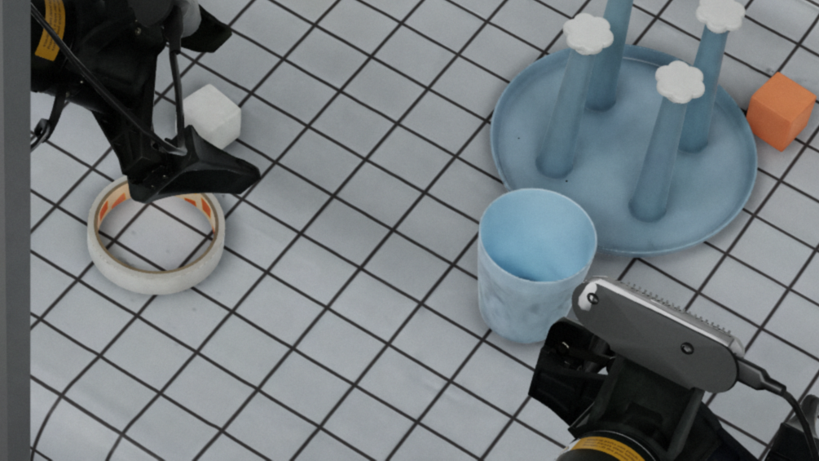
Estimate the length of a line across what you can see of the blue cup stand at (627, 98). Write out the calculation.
Physical size: about 16.9 cm
Endpoints: (557, 50), (753, 185)
Size in pixels = sqrt((753 - 557)^2 + (185 - 50)^2) = 238 px
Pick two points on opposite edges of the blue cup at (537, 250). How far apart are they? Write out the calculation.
Physical size: about 9.9 cm
Endpoints: (537, 188), (537, 341)
Size in pixels = 341 - 188 = 153 px
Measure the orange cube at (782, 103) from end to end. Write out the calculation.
Physical size: about 4.6 cm
Endpoints: (760, 138), (797, 83)
Size in pixels = sqrt((797 - 760)^2 + (138 - 83)^2) = 66 px
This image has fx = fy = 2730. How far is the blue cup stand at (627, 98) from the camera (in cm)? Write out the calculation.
Depth = focal length * physical size / size in pixels = 2730 * 16.9 / 238 = 193.9 cm
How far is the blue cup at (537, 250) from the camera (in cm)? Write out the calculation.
Depth = focal length * physical size / size in pixels = 2730 * 9.9 / 153 = 176.6 cm
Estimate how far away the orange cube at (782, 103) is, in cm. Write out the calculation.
Depth = focal length * physical size / size in pixels = 2730 * 4.6 / 66 = 190.3 cm
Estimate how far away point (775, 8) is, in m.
1.968
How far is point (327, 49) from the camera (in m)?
1.910
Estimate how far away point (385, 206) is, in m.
1.827
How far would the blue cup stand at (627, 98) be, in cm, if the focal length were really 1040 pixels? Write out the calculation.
Depth = focal length * physical size / size in pixels = 1040 * 16.9 / 238 = 73.8 cm
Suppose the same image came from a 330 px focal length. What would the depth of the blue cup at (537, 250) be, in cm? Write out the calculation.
Depth = focal length * physical size / size in pixels = 330 * 9.9 / 153 = 21.4 cm
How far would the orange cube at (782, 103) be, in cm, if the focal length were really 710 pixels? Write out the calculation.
Depth = focal length * physical size / size in pixels = 710 * 4.6 / 66 = 49.5 cm
